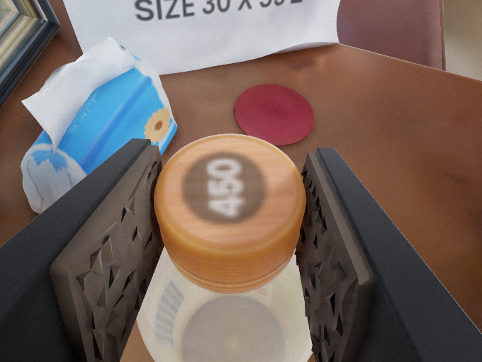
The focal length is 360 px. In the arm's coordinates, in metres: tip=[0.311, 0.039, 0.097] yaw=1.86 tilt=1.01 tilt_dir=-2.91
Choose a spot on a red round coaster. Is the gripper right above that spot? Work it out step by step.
Red round coaster: pixel (290, 110)
Spot straight below the gripper: (214, 322)
Gap right in the image ≈ 0.072 m
Gap up in the image ≈ 0.271 m
Image right, in the arm's axes = (cos(yaw), sin(yaw)) = (cos(1.86), sin(1.86)) = (-0.285, 0.958)
Image up, in the arm's axes = (-sin(yaw), cos(yaw)) = (-0.958, -0.285)
Move = gap right × image right + gap up × image up = 0.072 × (-0.285, 0.958) + 0.271 × (-0.958, -0.285) = (-0.280, -0.008) m
Goal = tip + move = (0.311, 0.039) + (-0.280, -0.008) = (0.031, 0.031) m
Length of the move = √((-0.280)² + (-0.008)²) = 0.280 m
Lined up (within 0.02 m)? 0.280 ≥ 0.02, so no
